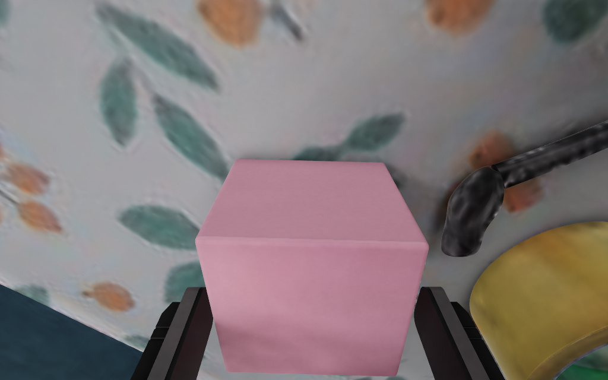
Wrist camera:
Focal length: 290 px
Distance of the black spoon at [485, 187] from the lens (cm)? Answer in JSON.
Answer:
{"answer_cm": 12.4}
What's the depth to the pink block at [320, 304] (cm)? Answer in JSON.
Answer:
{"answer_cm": 9.9}
Find out if the point at [256, 165] is farther than 5 cm from the camera
Answer in JSON.
Answer:
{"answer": true}
